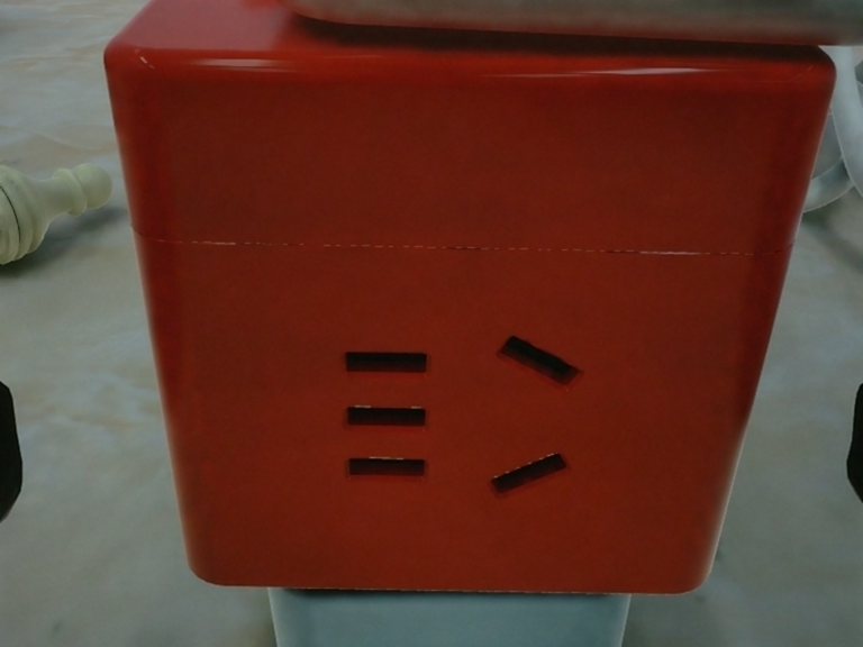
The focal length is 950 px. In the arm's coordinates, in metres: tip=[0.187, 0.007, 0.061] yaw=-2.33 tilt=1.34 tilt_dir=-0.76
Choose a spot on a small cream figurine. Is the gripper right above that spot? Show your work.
Small cream figurine: at (26, 212)
Where the gripper would land: (441, 526)
Error right in the picture ~ -0.093 m
Error up in the picture ~ 0.114 m
Picture right, in the arm's axes = (cos(yaw), sin(yaw)) = (cos(-2.33), sin(-2.33)) = (-0.688, -0.725)
Picture up, in the arm's axes = (-sin(yaw), cos(yaw)) = (0.725, -0.688)
Move = error right * picture right + error up * picture up = -0.093 * (-0.688, -0.725) + 0.114 * (0.725, -0.688) = (0.147, -0.011) m
Target = tip + move = (0.187, 0.007) + (0.147, -0.011) = (0.334, -0.004) m
Length of the move = sqrt(0.147**2 + (-0.011)**2) = 0.147 m
Lined up (within 0.02 m)? 0.147 >= 0.02, so no
